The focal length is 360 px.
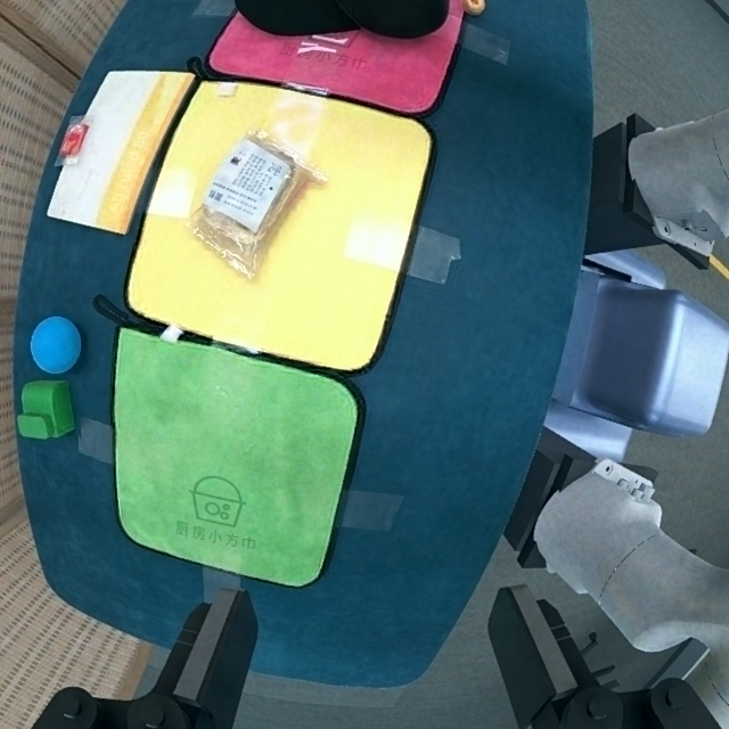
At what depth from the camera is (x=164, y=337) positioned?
340mm

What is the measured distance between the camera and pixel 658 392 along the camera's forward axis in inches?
15.09

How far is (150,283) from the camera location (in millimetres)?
330

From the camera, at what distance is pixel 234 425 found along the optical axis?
36.1 cm

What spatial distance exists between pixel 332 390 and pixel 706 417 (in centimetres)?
59.6

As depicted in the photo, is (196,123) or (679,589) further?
(196,123)

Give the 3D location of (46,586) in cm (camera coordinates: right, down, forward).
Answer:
(-72.8, 50.7, 47.5)

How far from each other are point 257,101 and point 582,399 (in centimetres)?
65.5

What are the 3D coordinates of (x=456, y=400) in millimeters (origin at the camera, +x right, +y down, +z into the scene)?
(99, 39, 379)

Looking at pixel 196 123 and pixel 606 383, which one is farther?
pixel 606 383

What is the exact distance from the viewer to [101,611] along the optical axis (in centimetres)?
39.8

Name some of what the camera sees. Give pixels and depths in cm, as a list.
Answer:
- wrapped bread [224, 221]: 29.3 cm
- red wrapped candy [76, 131]: 27.3 cm
- pink cloth [417, 90]: 31.8 cm
- green cloth [201, 471]: 36.7 cm
- blue ball [58, 335]: 28.3 cm
- green toy block [40, 395]: 30.5 cm

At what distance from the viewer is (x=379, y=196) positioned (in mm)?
336

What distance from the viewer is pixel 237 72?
29.7cm

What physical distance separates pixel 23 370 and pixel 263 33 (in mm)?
530

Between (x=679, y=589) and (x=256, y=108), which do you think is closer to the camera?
(x=679, y=589)

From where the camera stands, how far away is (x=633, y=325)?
44.6 centimetres

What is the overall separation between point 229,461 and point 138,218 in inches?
11.46
